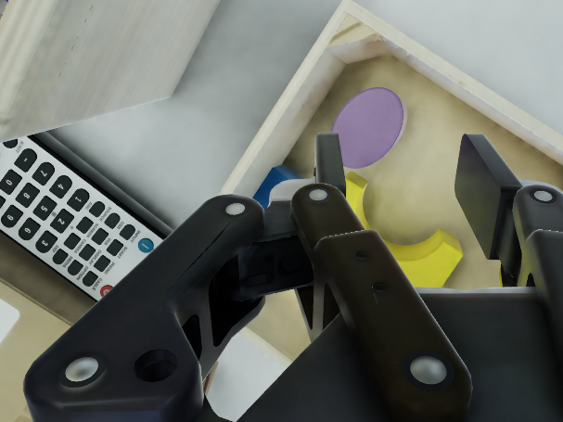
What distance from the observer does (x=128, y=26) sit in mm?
163

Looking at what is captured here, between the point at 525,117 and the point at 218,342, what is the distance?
5.12 inches

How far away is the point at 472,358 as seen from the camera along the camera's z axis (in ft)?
0.274

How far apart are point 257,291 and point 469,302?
4.9cm

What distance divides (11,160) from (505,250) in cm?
22.2

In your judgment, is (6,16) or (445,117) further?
(445,117)

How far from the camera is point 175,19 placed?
202 millimetres

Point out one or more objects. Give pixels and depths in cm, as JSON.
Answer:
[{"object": "purple oval block", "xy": [381, 112], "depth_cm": 19.6}]

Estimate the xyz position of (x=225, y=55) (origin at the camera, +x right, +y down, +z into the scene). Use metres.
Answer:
(-0.027, -0.076, 0.257)

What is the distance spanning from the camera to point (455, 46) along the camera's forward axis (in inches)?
9.65

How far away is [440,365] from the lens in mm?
73

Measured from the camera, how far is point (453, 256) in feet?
0.724

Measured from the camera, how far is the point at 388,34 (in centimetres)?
18.6

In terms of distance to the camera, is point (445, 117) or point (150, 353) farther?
point (445, 117)

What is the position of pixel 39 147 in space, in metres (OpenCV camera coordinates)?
(-0.110, -0.030, 0.255)

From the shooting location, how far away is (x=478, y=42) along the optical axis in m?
0.244

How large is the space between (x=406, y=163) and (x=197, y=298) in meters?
0.170
